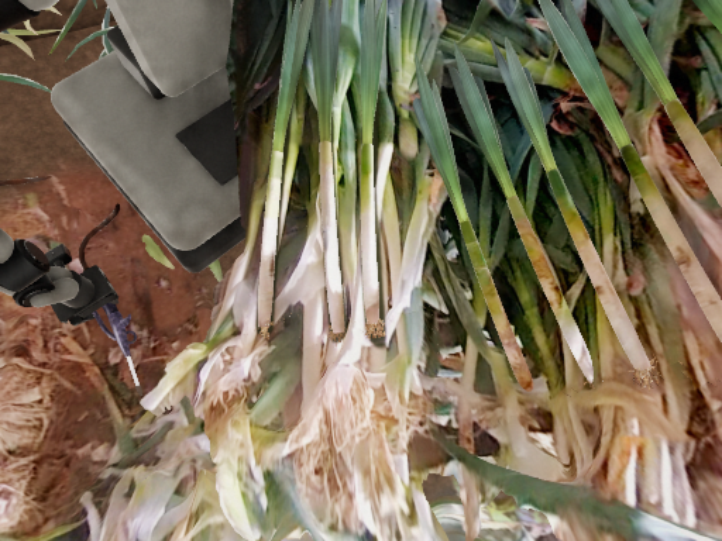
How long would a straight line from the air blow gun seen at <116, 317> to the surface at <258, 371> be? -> 449 mm
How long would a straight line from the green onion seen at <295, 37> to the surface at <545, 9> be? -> 346 mm
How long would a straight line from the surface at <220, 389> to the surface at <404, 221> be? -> 341 mm
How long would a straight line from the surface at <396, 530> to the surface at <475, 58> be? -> 680 mm
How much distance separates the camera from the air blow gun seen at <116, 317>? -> 939 mm
